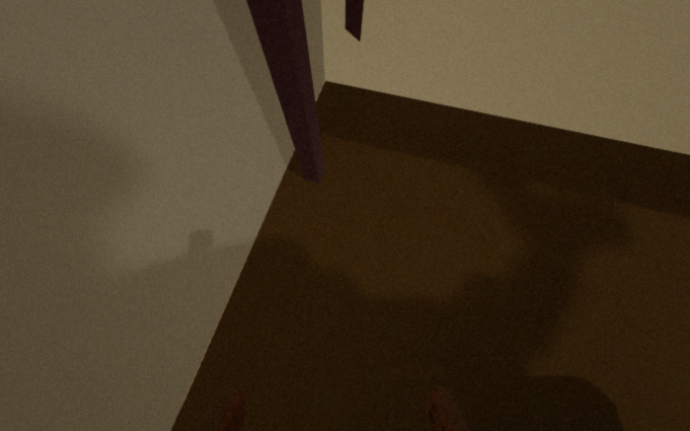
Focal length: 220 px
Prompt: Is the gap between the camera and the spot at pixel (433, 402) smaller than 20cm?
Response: Yes.

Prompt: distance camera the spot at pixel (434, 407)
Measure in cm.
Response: Approximately 8.1cm.

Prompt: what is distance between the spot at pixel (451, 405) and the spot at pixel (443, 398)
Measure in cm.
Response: Roughly 0.3cm in a straight line.

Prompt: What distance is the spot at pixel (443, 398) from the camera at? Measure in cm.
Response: Roughly 8.1cm from the viewpoint.

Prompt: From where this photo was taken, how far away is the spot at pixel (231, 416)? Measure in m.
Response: That's 0.075m.

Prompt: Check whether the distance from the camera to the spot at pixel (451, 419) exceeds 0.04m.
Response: Yes.

